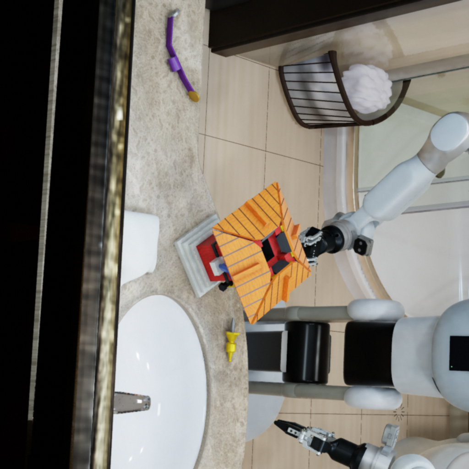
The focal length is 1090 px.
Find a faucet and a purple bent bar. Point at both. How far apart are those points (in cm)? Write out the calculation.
Faucet: pixel (132, 399), depth ~ 214.1 cm
Purple bent bar: pixel (175, 67), depth ~ 241.6 cm
Gap across the image ~ 69.7 cm
Depth gap = 241.6 - 214.1 = 27.5 cm
Total distance = sqrt(gap across the image**2 + depth gap**2) = sqrt(69.7**2 + 27.5**2) = 74.9 cm
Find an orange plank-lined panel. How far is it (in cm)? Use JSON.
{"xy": [288, 282], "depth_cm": 233.6}
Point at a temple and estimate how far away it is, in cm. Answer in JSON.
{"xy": [247, 249], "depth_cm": 226.7}
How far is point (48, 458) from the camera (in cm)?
206.6
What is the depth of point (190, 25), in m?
2.485
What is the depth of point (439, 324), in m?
2.505
